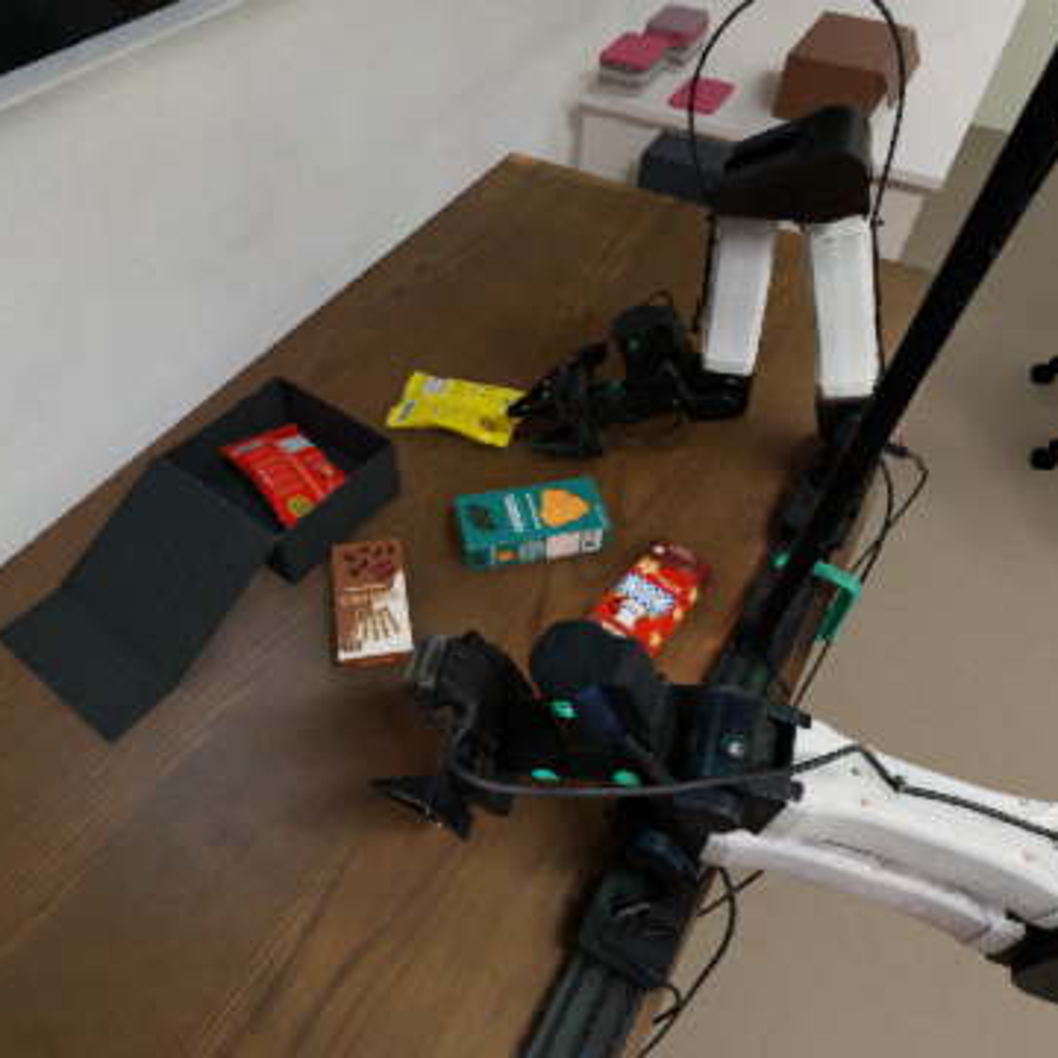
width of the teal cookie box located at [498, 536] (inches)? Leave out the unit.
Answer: 3.3
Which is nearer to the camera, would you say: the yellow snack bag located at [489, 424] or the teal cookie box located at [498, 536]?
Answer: teal cookie box
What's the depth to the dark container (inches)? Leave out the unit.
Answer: 34.1
